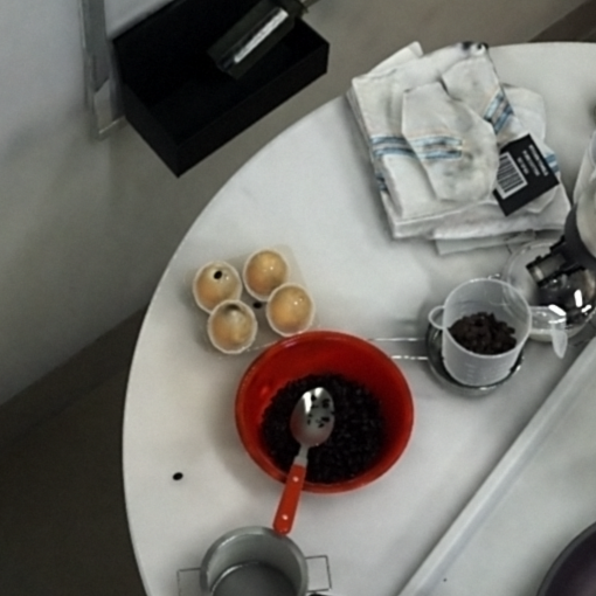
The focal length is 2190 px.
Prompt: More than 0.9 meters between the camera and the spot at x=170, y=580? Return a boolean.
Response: true

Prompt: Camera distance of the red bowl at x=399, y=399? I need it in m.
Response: 2.02 meters

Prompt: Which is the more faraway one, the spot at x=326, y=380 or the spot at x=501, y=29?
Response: the spot at x=501, y=29

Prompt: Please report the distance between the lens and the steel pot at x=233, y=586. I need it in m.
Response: 1.98 meters

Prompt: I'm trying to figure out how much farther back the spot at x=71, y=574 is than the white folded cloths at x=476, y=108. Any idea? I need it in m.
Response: 0.60 meters

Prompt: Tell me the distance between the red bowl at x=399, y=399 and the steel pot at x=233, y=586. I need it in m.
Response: 0.23 meters

